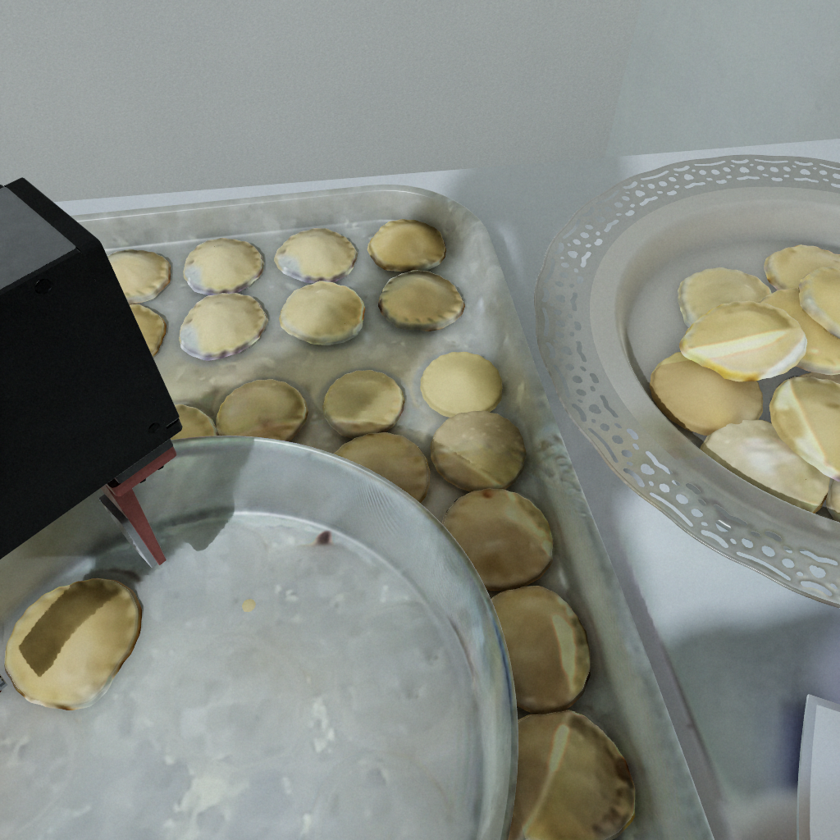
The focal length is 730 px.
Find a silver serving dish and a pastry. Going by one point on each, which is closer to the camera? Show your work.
Silver serving dish: at (786, 214), depth ≈ 41.2 cm
Pastry: at (418, 311), depth ≈ 47.6 cm
Compare the depths: 41.2 < 47.6
Closer: silver serving dish
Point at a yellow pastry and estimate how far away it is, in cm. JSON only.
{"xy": [82, 617], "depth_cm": 32.7}
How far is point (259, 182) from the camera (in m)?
1.627
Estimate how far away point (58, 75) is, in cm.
138.2
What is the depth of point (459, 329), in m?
0.477
